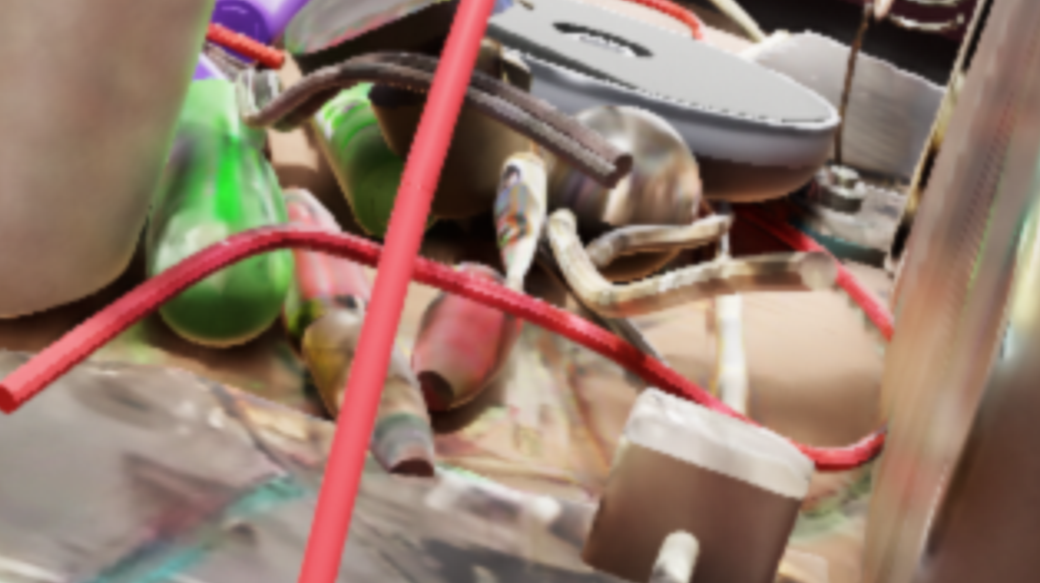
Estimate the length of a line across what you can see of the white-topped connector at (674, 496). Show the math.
True size ≈ 2.4 cm
Opposite edges: (610, 473), (787, 537)
Size in pixels = √((787 - 610)² + (537 - 473)²) = 188 px
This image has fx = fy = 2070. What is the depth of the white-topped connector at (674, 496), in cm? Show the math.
Depth = focal length × true size / size in pixels = 2070 × 2.4 / 188 = 26.4 cm
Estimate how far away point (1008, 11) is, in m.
0.366
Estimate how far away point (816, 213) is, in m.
0.424
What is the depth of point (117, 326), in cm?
23.4
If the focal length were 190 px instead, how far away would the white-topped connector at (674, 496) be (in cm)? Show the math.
Depth = focal length × true size / size in pixels = 190 × 2.4 / 188 = 2.4 cm
